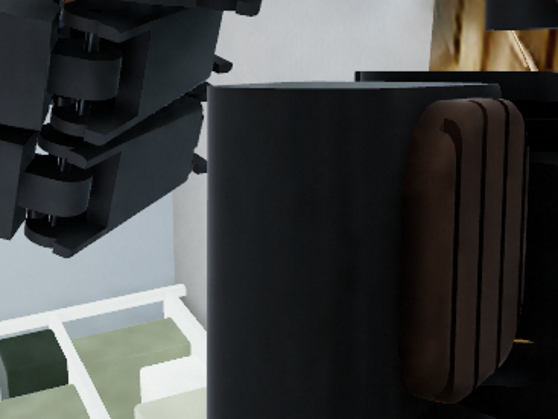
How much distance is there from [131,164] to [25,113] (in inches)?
1.11

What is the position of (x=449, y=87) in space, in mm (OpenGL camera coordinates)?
(10, 7, -51)

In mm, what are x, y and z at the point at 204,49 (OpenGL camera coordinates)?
(-15, 33, -171)

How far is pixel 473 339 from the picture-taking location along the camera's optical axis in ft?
0.167

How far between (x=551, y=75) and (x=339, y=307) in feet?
0.100

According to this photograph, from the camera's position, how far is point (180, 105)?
0.580 ft

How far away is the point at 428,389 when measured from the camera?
4.8 cm

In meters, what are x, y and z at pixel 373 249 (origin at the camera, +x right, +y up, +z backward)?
(0.005, -0.002, -0.045)

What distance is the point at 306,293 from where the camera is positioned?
0.044 meters

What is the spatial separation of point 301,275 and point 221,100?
0.033ft

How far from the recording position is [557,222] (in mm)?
65

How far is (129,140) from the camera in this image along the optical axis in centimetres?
15.6

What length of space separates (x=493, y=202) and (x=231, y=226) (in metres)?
0.017

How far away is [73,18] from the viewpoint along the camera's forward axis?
133mm

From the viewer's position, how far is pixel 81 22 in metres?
0.133

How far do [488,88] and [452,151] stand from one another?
0.013 meters

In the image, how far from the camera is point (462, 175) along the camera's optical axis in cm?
4.7
